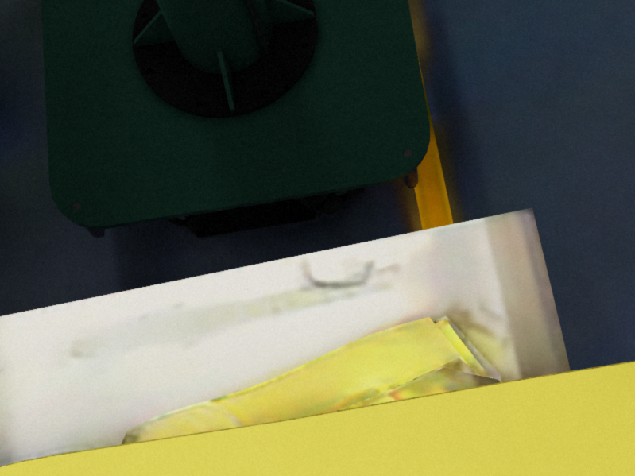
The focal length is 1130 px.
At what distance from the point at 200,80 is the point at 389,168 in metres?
0.280

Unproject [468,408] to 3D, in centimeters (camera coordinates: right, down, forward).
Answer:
(9.3, 10.5, 69.1)

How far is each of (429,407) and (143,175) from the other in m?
0.867

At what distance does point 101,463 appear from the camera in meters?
0.708

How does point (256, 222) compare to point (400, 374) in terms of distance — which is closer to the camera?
point (400, 374)

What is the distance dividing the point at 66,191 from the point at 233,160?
220mm

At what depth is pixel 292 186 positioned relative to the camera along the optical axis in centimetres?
145.4

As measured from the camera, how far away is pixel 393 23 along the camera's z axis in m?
1.520

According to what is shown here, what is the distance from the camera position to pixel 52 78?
1554 millimetres

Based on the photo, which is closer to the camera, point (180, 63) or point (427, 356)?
point (427, 356)

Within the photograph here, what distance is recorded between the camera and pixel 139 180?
148.4 centimetres

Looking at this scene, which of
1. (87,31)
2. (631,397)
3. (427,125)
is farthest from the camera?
(87,31)

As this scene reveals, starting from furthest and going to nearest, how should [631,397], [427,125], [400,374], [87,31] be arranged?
[87,31], [427,125], [400,374], [631,397]

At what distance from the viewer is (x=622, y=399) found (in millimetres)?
686

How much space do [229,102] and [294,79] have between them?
91mm

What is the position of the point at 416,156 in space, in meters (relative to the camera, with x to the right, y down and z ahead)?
(0.127, -0.105, 1.447)

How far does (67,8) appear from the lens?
1591 mm

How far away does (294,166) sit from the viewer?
4.802 feet

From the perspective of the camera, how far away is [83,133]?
1518 millimetres

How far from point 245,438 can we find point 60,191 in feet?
2.840

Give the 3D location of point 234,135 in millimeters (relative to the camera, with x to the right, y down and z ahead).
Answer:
(-107, -134, 1490)

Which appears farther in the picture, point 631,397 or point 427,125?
point 427,125

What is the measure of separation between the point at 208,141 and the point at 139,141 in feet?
0.302
